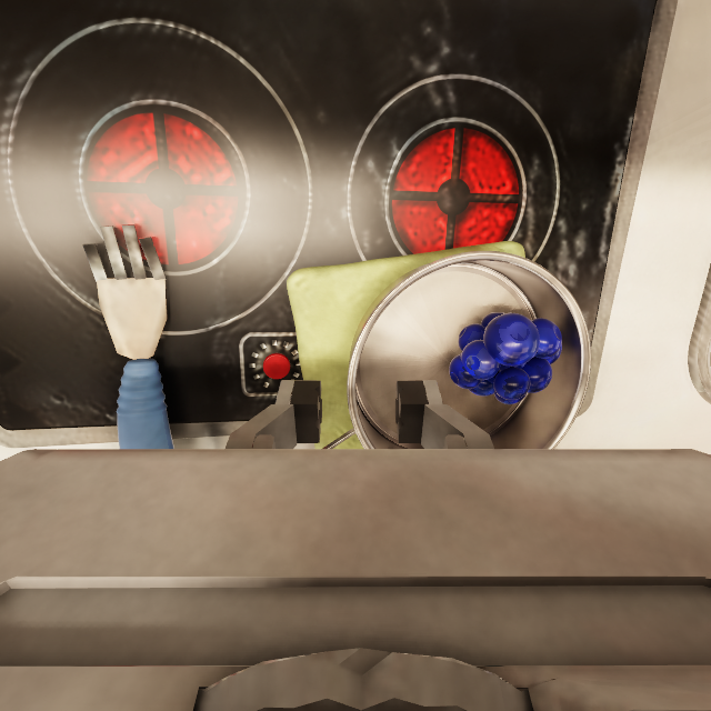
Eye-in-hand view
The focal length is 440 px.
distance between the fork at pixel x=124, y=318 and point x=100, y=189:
2 in
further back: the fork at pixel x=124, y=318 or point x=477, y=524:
the fork at pixel x=124, y=318
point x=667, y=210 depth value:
8 in
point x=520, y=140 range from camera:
7 in
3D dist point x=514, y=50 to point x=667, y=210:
4 in
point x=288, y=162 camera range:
7 in
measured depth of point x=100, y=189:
6 in
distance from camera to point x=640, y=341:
9 in
